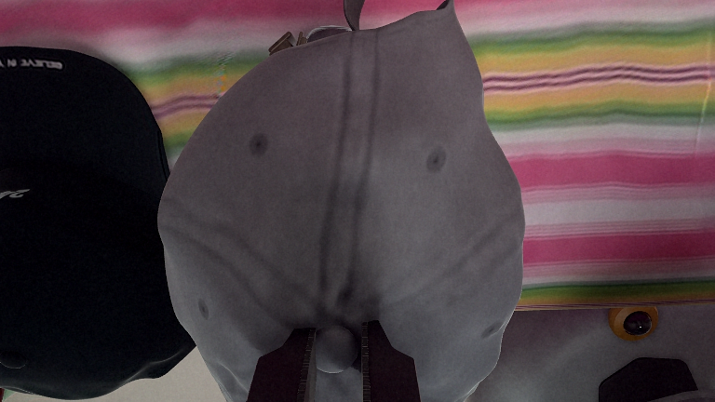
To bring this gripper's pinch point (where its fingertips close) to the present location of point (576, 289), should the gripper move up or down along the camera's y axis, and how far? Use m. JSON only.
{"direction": "down", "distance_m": 0.048}

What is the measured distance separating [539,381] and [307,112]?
0.697m

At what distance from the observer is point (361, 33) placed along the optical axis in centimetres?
15.5

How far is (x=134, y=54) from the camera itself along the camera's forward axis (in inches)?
12.75

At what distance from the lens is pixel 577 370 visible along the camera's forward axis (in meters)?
0.665

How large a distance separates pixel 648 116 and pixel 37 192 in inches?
18.04

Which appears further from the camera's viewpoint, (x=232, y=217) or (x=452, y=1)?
(x=452, y=1)

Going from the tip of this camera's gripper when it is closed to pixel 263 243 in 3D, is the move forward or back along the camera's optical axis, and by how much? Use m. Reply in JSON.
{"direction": "back", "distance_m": 0.022}

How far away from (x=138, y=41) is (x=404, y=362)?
1.056ft

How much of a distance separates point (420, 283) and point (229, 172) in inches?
2.74

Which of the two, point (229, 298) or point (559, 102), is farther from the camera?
point (559, 102)

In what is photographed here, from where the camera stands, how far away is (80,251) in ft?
0.887

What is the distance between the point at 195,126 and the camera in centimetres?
33.8

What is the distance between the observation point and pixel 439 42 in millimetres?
149

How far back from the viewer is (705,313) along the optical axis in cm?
64.0

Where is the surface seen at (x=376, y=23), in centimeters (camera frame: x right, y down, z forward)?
(1.4, -13.4, 32.0)

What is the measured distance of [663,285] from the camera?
0.398m

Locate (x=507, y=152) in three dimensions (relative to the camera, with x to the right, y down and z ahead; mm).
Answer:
(125, -41, 350)

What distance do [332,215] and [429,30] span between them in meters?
0.077

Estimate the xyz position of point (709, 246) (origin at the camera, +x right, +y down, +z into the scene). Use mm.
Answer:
(316, 40, 379)

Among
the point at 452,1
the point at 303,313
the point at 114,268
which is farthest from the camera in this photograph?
the point at 114,268

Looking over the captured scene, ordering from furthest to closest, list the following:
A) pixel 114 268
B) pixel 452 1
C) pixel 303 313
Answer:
pixel 114 268, pixel 452 1, pixel 303 313

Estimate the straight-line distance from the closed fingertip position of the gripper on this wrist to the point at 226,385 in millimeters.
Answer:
56

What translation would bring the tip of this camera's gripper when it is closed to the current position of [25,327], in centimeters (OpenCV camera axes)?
(-19.4, 3.9, 10.8)

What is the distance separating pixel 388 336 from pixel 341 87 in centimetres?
8.3

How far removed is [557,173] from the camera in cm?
35.7
